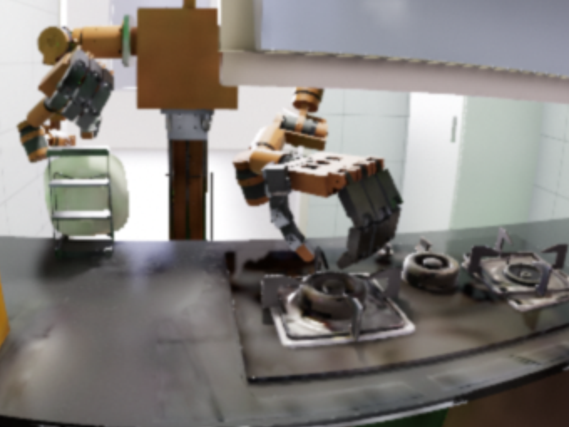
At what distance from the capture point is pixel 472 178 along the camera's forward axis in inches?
91.70

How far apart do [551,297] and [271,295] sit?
0.51m

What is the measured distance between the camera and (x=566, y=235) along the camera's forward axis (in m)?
1.06

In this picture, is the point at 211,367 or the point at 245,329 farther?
the point at 245,329

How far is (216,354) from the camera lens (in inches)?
23.34

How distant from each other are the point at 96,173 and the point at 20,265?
0.24 meters

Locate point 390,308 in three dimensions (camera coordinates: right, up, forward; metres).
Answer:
(0.170, -0.154, 0.696)

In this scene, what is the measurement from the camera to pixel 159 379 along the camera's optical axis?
1.732 ft

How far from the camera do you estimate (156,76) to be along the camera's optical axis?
46.63 inches

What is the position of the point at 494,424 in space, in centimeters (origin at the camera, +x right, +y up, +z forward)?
(56.5, -57.3, 103.2)

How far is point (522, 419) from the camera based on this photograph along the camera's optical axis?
3.031ft

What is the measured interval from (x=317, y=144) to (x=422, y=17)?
788 millimetres

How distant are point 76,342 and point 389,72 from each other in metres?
0.53

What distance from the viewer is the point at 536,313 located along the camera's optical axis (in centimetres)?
67.9

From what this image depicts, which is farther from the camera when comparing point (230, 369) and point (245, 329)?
point (245, 329)

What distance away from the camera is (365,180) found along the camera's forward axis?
0.69 meters

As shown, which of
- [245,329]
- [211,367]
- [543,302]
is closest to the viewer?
[211,367]
